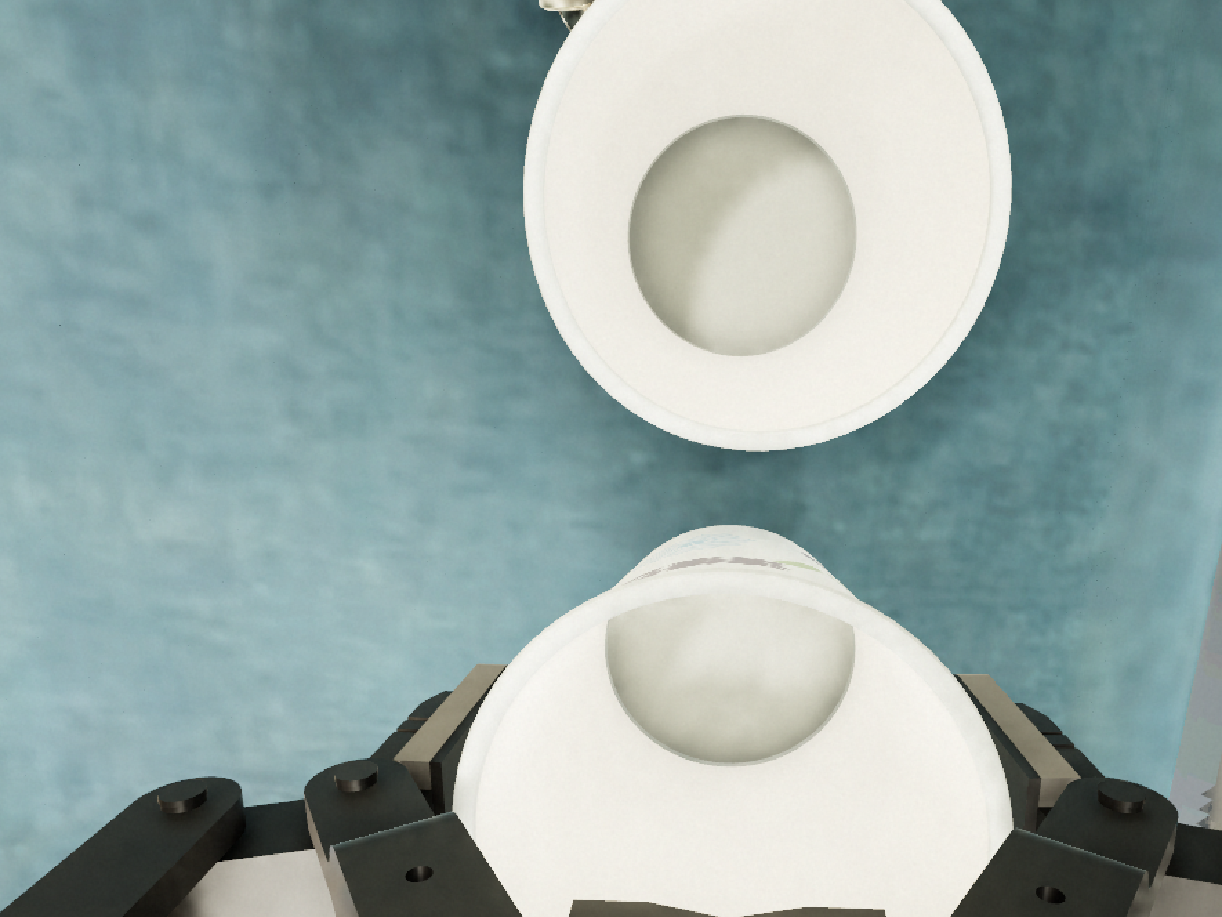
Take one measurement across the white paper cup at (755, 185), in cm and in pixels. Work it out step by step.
Physical size ≈ 7.2 cm
Opposite edges: (523, 185), (1010, 185)
Size in pixels = 1010 − 523 = 487 px
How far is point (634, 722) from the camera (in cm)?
19.2
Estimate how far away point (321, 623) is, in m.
0.237
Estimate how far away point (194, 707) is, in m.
0.244
